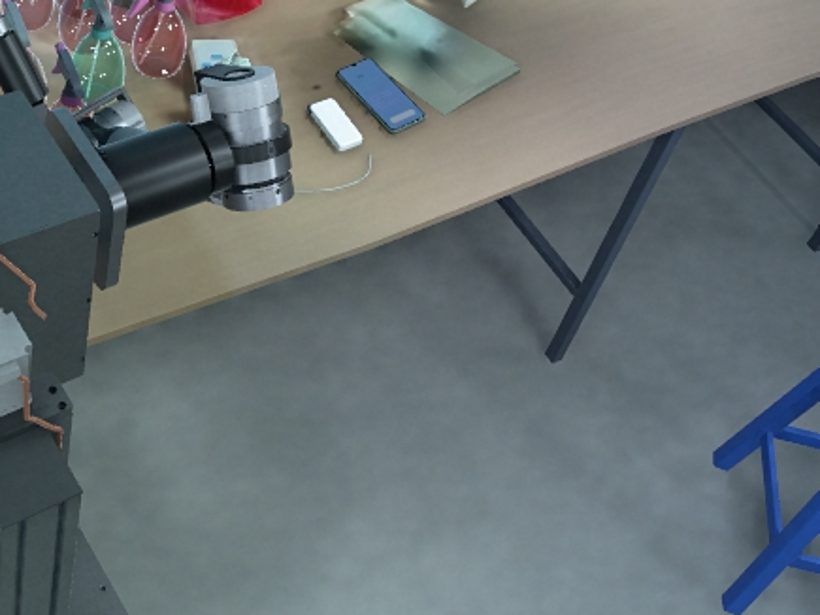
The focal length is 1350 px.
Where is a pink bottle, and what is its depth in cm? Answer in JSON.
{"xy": [159, 59], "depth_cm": 218.1}
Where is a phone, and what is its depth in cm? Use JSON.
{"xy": [372, 83], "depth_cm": 228.6}
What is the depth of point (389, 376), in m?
2.844
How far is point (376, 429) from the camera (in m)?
2.746
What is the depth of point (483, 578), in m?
2.561
